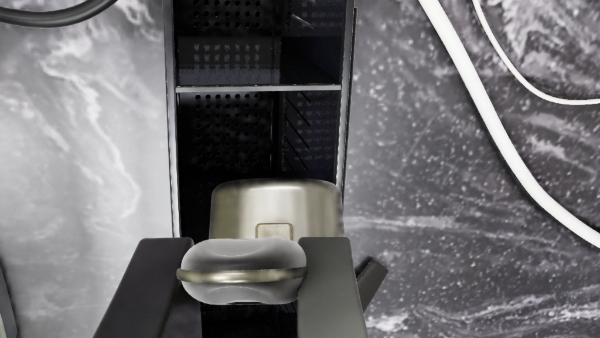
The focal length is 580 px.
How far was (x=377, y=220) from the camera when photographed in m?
0.357

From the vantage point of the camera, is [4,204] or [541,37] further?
[541,37]

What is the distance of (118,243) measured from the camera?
12.54 inches

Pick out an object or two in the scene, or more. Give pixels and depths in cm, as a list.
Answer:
- black power cord (39, 17): 24.6 cm
- thick white power cable (483, 108): 33.7 cm

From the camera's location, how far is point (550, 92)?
35.6 cm

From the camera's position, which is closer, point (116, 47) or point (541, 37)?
point (116, 47)

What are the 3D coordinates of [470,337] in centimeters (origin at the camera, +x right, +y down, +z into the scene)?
(12.1, 11.9, 41.3)

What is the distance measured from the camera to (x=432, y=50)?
32.6 centimetres

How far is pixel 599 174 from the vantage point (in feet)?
1.279

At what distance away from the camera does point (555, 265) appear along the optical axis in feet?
1.344

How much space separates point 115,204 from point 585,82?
28.7 cm

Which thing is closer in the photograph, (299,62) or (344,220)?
(299,62)

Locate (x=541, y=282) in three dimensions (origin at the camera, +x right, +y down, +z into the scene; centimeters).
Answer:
(17.0, 8.0, 41.2)

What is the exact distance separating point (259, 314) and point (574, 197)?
0.732 ft

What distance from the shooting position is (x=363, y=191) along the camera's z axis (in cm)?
34.7

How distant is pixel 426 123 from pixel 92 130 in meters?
0.185

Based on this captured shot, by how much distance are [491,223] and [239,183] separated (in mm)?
260

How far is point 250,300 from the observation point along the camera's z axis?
0.224ft
